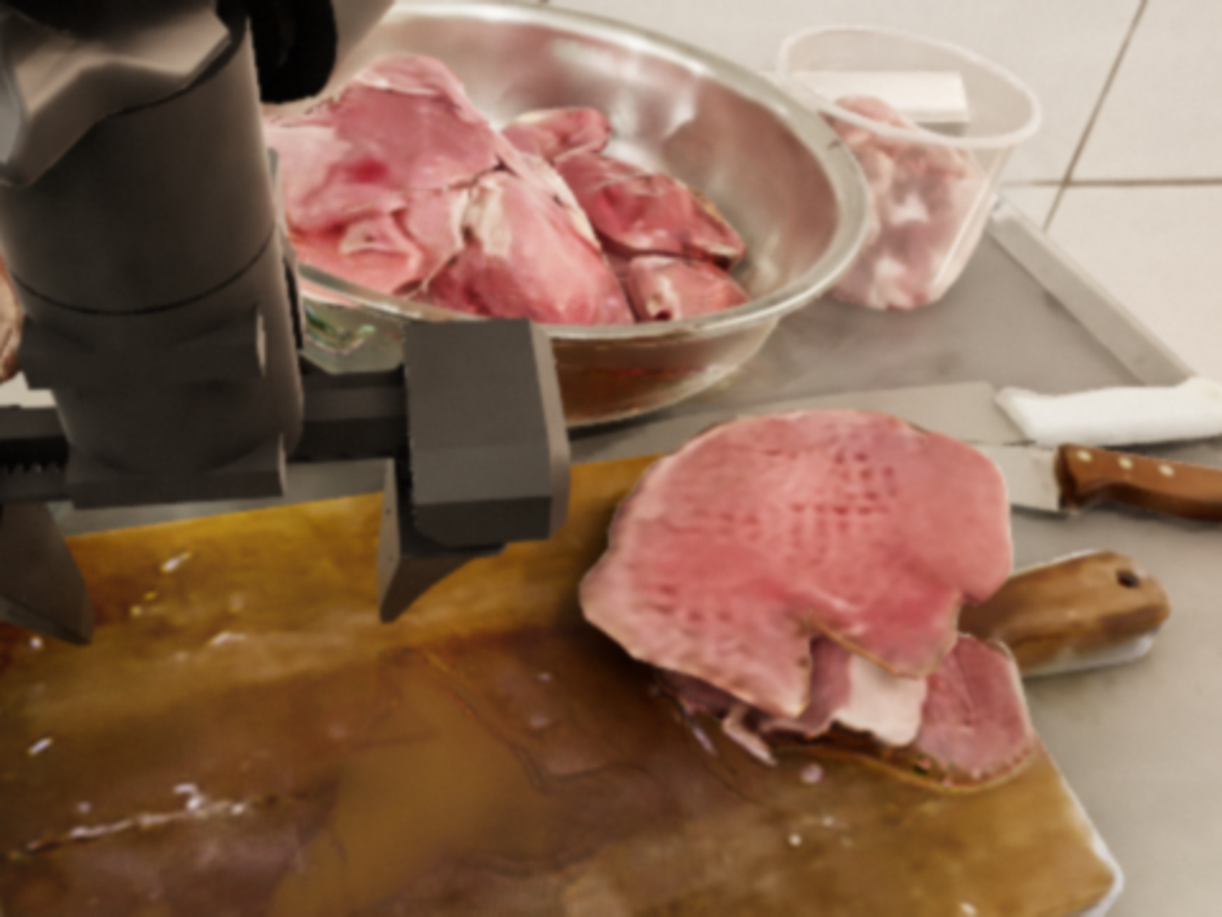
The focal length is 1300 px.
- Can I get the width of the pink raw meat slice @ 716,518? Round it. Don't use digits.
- five inches
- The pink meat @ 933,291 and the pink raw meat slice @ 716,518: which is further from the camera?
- the pink meat
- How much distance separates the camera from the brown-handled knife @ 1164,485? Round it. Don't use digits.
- twenty-four inches
